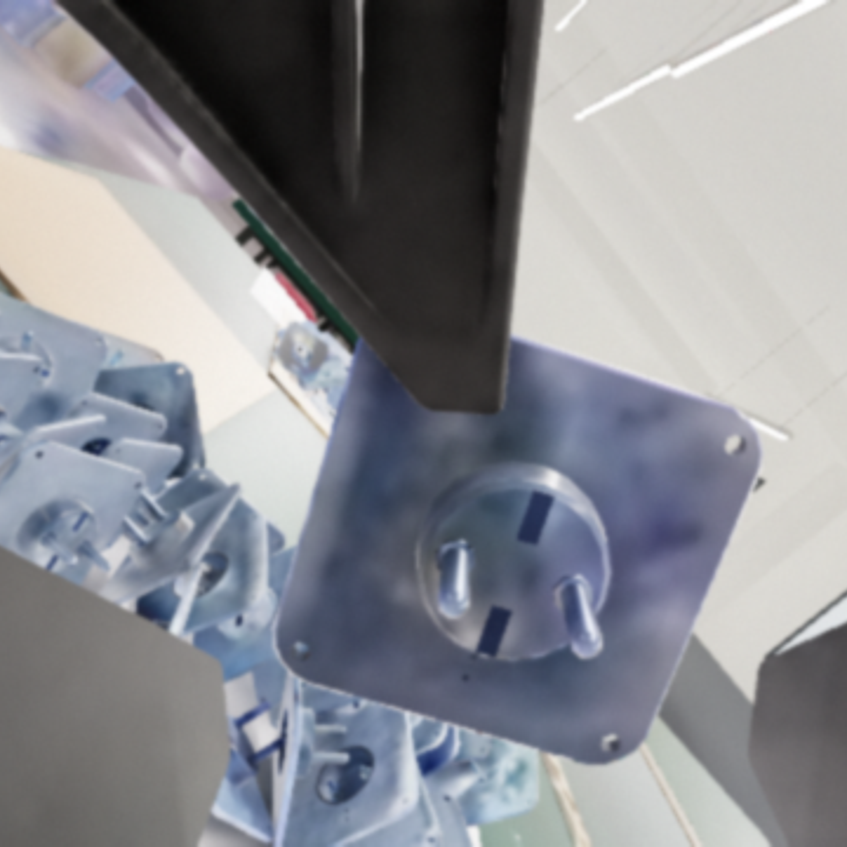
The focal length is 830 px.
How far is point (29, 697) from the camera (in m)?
0.047
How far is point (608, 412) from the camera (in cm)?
12.6
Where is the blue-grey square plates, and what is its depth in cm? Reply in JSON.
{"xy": [297, 349], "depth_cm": 109.3}
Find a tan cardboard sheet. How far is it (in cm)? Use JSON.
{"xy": [67, 276], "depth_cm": 62.9}
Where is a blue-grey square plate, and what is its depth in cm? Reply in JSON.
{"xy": [518, 631], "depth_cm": 12.5}
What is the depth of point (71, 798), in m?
0.052
